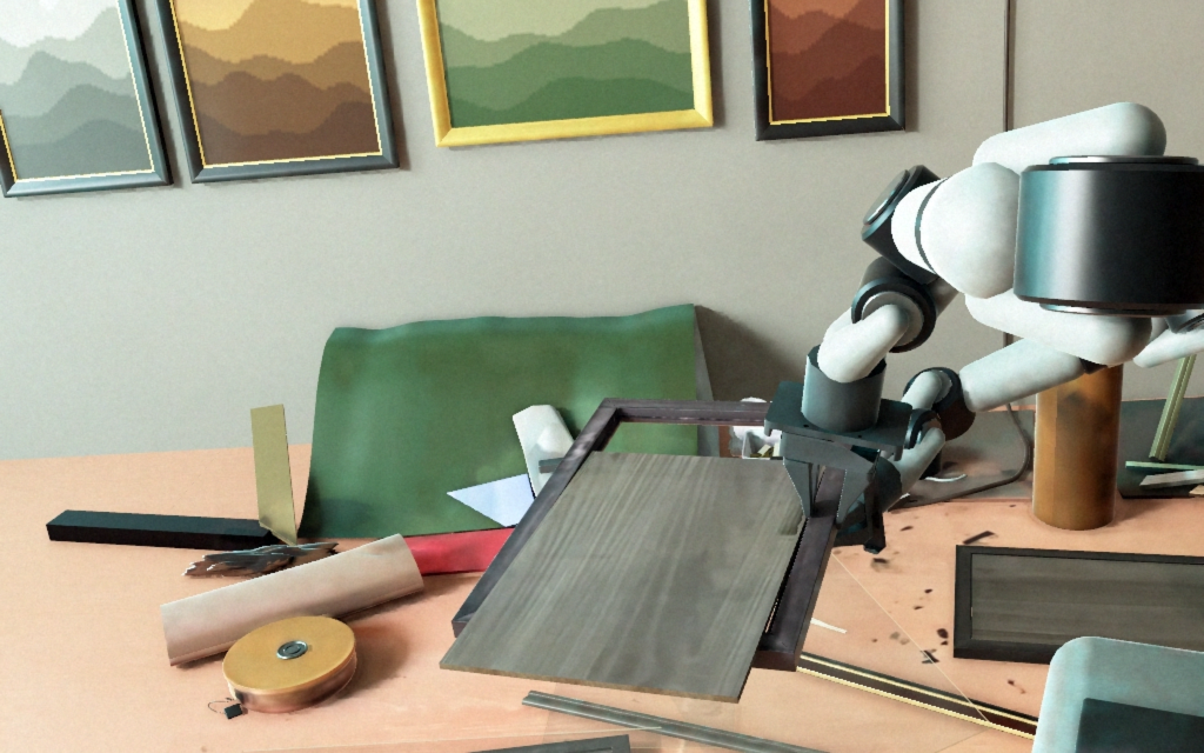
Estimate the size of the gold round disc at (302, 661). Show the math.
Physical size ≈ 15.7 cm
Endpoints: (228, 683), (354, 646)
Apparent size = √((354 - 228)² + (683 - 646)²) = 131 px
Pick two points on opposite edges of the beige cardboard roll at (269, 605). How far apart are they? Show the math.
Physical size ≈ 34.4 cm
Endpoints: (164, 637), (414, 561)
Apparent size = √((414 - 164)² + (637 - 561)²) = 261 px
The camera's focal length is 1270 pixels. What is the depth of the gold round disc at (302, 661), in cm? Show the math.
Distance from the camera = focal length × physical size / apparent size = 1270 × 15.7 / 131 = 152.2 cm
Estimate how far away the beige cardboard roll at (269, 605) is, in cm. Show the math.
Distance from the camera = focal length × physical size / apparent size = 1270 × 34.4 / 261 = 167.4 cm
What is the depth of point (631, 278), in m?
2.19
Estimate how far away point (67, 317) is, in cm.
229.5
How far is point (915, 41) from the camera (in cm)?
201.7
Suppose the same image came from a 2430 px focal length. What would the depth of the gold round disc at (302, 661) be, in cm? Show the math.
Distance from the camera = focal length × physical size / apparent size = 2430 × 15.7 / 131 = 291.2 cm
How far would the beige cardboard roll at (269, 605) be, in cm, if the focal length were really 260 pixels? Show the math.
Distance from the camera = focal length × physical size / apparent size = 260 × 34.4 / 261 = 34.3 cm
